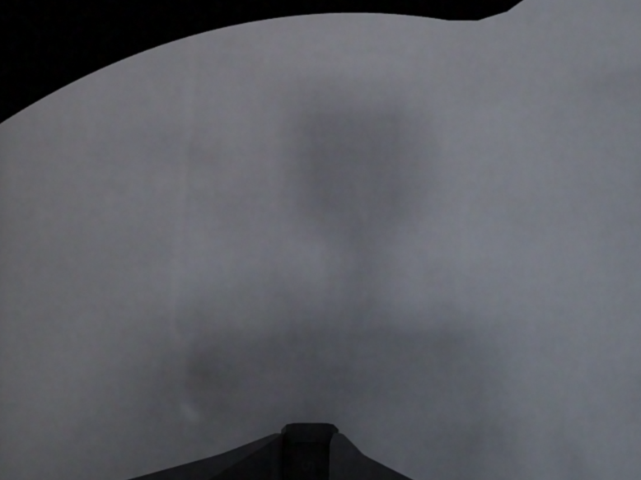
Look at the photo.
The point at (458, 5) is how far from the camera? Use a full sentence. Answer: The estimated depth of the point at (458, 5) from the camera is 1.5 cm.
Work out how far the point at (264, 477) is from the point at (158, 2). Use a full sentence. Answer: The distance of the point at (264, 477) from the point at (158, 2) is about 10.0 cm.
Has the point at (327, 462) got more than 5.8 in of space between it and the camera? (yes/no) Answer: no
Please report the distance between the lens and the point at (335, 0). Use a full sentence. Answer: From the lens, the point at (335, 0) is about 1.6 cm away.
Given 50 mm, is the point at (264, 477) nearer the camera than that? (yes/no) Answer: no
